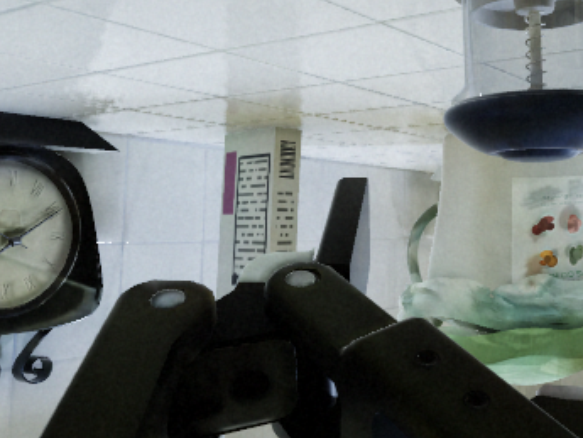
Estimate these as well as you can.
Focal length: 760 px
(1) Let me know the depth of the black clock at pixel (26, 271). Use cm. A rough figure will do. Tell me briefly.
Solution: That's 72 cm.
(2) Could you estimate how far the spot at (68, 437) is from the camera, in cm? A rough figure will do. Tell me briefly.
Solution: Roughly 9 cm from the viewpoint.
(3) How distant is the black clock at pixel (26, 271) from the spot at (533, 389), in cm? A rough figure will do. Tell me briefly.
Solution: Close to 122 cm.
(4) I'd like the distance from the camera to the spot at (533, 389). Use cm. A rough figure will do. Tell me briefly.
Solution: It's 163 cm away.
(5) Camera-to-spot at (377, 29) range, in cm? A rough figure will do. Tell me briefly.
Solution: Maybe 38 cm.
